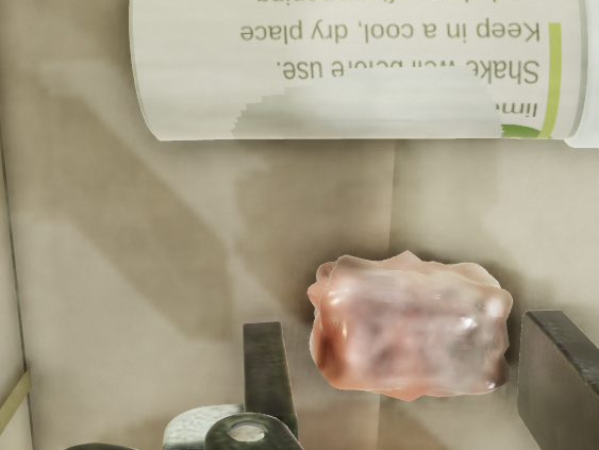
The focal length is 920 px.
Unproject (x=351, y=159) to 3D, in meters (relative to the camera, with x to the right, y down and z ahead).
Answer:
(0.010, -0.012, 0.168)

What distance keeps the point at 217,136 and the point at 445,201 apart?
0.156ft

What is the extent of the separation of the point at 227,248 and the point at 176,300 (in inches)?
0.58

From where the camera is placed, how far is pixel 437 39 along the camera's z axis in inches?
5.22

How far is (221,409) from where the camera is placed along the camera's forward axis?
13.7 cm

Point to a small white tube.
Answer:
[471,73]

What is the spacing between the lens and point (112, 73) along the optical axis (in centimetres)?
16.5

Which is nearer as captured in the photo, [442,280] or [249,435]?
[249,435]

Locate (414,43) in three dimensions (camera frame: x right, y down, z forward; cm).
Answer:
(1.7, -2.6, 13.3)

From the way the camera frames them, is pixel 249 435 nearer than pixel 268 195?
Yes

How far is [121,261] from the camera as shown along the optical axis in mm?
175

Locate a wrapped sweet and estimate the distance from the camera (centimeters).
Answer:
(405, 338), 15.7 centimeters

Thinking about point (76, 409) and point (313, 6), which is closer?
point (313, 6)

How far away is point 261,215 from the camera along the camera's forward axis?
172 mm

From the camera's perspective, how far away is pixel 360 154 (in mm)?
168

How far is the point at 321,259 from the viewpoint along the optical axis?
0.174 meters

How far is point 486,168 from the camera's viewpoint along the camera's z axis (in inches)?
6.64

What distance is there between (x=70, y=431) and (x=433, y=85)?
105 mm
